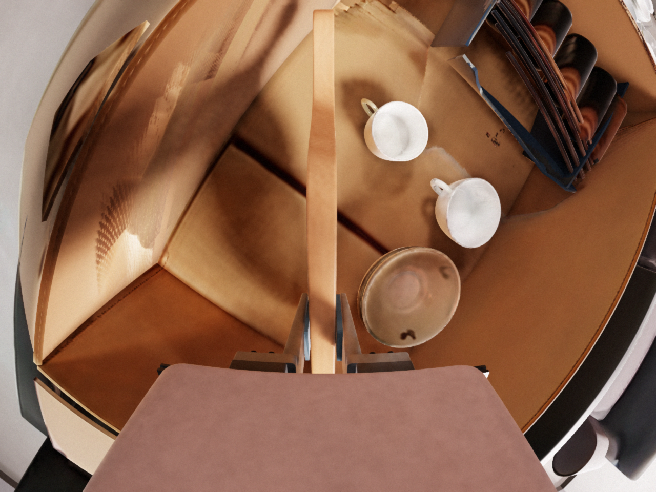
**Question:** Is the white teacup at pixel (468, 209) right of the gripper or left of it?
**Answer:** right

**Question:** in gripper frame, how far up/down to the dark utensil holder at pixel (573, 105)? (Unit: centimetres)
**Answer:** up 19.1 cm

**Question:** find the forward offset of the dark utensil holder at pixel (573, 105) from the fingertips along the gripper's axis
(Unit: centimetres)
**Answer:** 10.6 cm

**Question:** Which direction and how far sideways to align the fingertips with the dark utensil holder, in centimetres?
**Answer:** right 30.4 cm

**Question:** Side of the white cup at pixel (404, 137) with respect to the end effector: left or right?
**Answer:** right

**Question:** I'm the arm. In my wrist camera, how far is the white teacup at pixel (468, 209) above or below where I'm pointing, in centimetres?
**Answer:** up 3.2 cm

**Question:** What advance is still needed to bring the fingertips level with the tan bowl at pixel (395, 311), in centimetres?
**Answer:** 15.5 cm

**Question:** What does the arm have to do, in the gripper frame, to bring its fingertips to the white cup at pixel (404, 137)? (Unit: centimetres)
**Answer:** right 10.1 cm, up 12.6 cm and forward 20.4 cm

